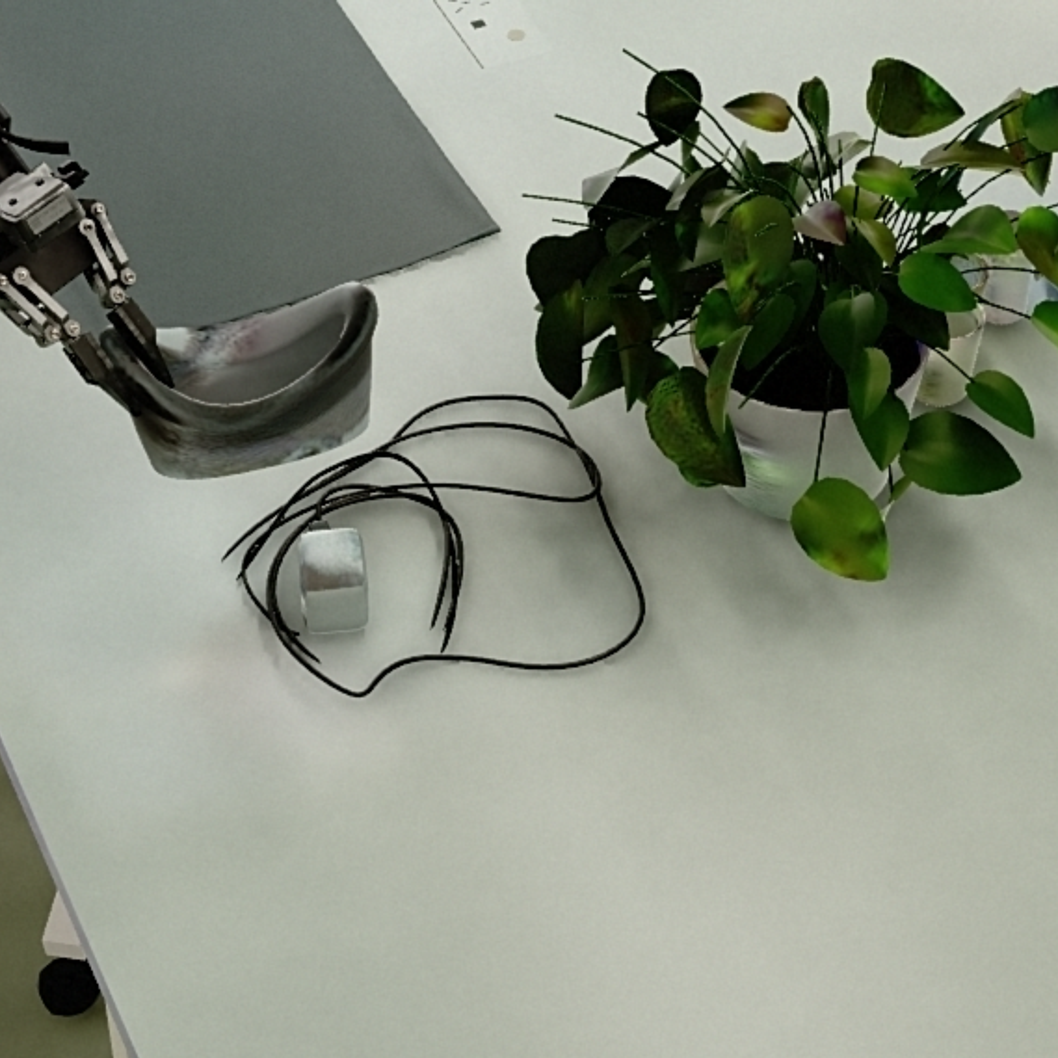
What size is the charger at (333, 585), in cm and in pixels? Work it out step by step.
Physical size ≈ 6.9 cm
Opposite edges: (329, 530), (337, 632)
Size in pixels = √((337 − 329)² + (632 − 530)²) = 102 px
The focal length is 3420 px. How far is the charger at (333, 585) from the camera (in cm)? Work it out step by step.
Depth = focal length × physical size ÷ size in pixels = 3420 × 6.9 ÷ 102 = 231.4 cm
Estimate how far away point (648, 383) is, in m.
2.365
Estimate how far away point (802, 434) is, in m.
2.281
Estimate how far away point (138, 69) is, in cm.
275.2
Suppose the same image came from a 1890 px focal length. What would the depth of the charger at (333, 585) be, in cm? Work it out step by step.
Depth = focal length × physical size ÷ size in pixels = 1890 × 6.9 ÷ 102 = 127.9 cm
